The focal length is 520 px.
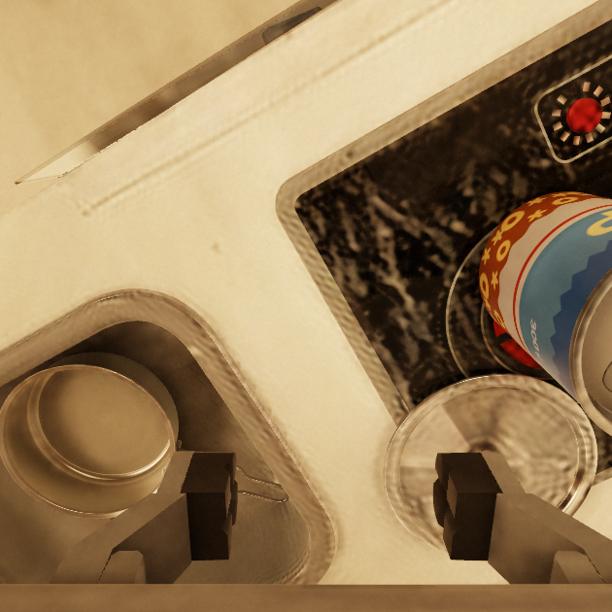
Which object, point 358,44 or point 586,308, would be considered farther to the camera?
point 358,44

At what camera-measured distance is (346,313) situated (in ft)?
0.723

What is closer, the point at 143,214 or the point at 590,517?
the point at 143,214

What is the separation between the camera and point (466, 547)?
11.5cm

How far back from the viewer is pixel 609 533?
264 mm

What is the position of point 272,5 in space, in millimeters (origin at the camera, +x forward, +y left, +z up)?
(786, 51, 459)

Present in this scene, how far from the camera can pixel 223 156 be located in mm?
204

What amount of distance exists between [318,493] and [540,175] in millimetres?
172

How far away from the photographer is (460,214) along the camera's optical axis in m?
0.208

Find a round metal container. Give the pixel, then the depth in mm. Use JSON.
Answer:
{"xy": [115, 451], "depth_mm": 318}

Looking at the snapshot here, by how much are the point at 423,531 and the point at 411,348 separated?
0.094m

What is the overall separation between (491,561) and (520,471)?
0.140 metres

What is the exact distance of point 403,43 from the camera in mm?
191

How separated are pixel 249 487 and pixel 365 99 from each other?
240 mm

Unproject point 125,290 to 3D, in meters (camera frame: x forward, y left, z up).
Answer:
(0.219, 0.076, 0.006)

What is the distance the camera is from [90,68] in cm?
81.2

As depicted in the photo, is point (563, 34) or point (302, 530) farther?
point (302, 530)

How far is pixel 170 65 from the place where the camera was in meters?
0.812
